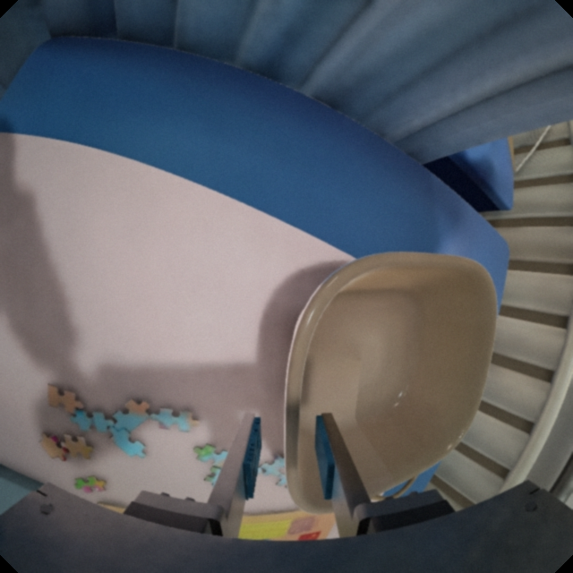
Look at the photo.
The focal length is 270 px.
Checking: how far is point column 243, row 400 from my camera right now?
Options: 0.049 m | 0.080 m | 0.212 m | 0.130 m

0.212 m

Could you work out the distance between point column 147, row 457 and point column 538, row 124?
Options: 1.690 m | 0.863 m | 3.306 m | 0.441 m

0.441 m

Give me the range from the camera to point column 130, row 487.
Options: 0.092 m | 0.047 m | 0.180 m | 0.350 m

0.180 m

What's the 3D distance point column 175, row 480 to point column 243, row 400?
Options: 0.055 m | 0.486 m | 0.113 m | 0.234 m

0.113 m

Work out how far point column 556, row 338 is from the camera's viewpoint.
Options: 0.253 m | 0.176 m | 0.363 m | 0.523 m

0.253 m

